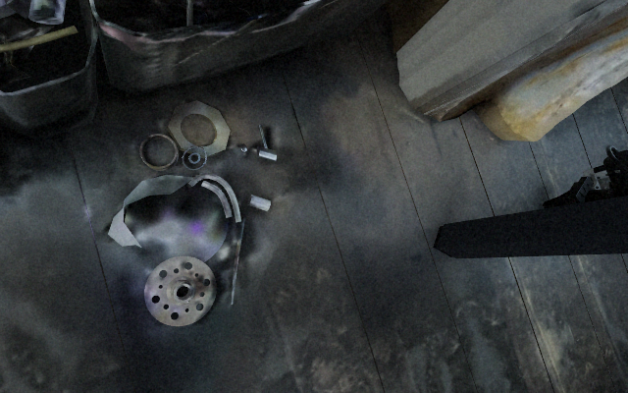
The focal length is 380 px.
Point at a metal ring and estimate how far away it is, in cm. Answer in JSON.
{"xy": [148, 140], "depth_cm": 58.1}
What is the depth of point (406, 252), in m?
0.726
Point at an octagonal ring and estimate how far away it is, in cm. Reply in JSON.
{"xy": [178, 135], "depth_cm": 59.5}
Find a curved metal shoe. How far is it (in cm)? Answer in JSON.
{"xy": [229, 203], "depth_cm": 61.6}
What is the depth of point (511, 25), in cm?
53.8
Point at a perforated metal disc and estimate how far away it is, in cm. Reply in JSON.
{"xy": [173, 263], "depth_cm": 56.6}
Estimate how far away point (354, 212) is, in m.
0.700
